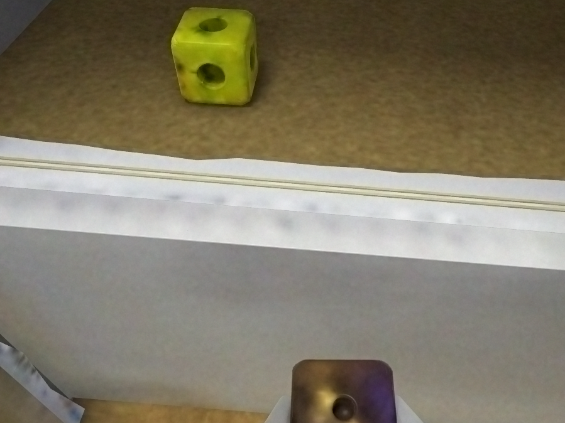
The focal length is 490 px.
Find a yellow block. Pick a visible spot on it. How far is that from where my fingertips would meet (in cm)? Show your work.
Where the fingertips would meet: at (340, 419), depth ≈ 19.3 cm
Yellow block: at (232, 68), depth ≈ 24.5 cm
Forward = object depth - fingertip depth = 24.5 - 19.3 = 5.2 cm
Right of the fingertips ≈ -5.2 cm
Down from the fingertips ≈ -15.3 cm
Distance = sqrt(forward^2 + right^2 + down^2) = sqrt(5.2^2 + (-5.2)^2 + (-15.3)^2) = 17.0 cm
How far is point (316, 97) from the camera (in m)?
0.27
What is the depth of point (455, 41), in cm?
31.4
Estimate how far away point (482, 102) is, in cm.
27.3
